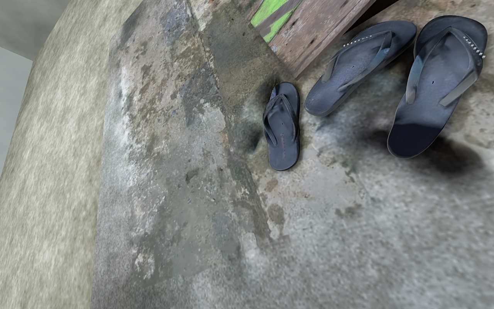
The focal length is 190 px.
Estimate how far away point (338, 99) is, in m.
0.485
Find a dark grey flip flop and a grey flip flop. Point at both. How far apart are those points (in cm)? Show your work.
Dark grey flip flop: pixel (280, 128), depth ~ 56.6 cm
Grey flip flop: pixel (439, 57), depth ~ 39.9 cm
Offset across the image ~ 32.6 cm
Depth offset = 56.6 - 39.9 = 16.7 cm
Total distance = sqrt(offset across the image**2 + depth offset**2) = sqrt(32.6**2 + 16.7**2) = 36.6 cm
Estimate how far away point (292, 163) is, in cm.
52.2
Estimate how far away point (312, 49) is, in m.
0.528
